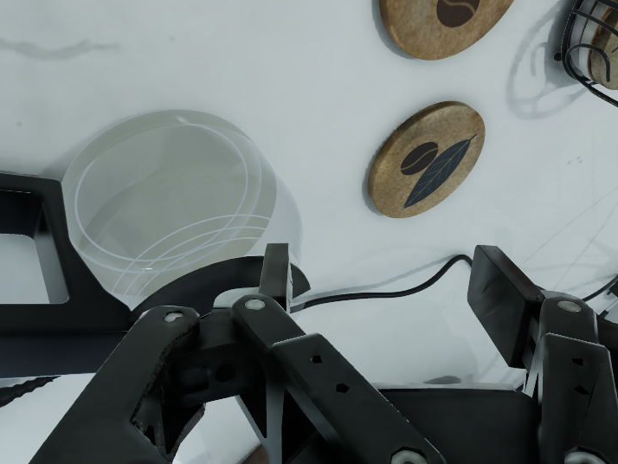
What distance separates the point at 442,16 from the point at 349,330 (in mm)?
312

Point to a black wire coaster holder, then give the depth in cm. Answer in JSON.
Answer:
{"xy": [563, 56], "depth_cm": 35.7}

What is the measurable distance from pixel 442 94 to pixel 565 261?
42.0 cm

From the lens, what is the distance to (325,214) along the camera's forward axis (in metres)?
0.364

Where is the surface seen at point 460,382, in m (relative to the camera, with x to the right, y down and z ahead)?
(0.238, 0.237, 0.798)

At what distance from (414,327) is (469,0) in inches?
14.79

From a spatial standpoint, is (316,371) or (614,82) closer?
(316,371)

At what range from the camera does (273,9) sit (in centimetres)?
24.2

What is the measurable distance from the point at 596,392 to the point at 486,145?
34.0 centimetres

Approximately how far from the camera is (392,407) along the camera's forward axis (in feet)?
0.269

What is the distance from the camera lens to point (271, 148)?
29.9 cm

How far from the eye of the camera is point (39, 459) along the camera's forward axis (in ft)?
0.247

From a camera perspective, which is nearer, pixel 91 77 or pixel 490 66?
pixel 91 77

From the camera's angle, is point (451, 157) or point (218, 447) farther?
point (218, 447)

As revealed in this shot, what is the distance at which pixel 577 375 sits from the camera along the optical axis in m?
0.092

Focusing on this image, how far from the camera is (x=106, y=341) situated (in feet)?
0.598

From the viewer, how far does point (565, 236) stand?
0.602 m

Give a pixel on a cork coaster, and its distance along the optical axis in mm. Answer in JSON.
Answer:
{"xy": [427, 157], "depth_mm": 361}

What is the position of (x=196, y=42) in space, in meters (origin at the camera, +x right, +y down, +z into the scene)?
(-0.053, -0.089, 0.235)
